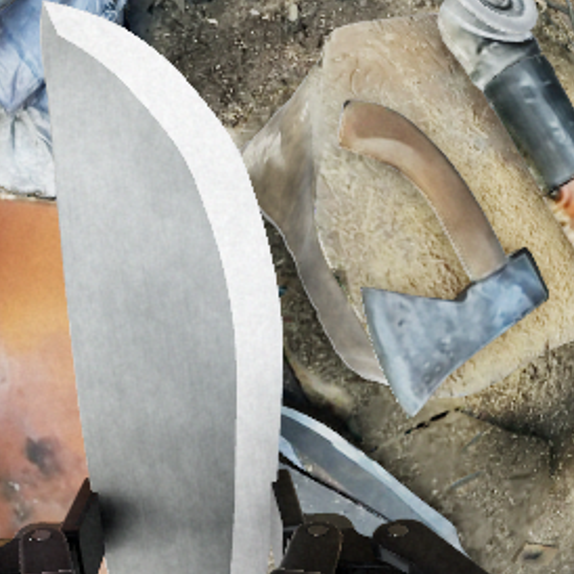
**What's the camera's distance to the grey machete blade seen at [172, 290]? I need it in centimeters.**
Approx. 13 centimeters

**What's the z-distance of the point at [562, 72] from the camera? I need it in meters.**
Approx. 0.58 meters

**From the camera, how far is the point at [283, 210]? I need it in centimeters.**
Approx. 47 centimeters

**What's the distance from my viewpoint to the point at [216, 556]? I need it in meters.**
Approx. 0.14 meters

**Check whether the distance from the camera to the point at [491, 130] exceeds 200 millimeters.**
Yep

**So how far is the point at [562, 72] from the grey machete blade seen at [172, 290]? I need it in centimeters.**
Approx. 69 centimeters

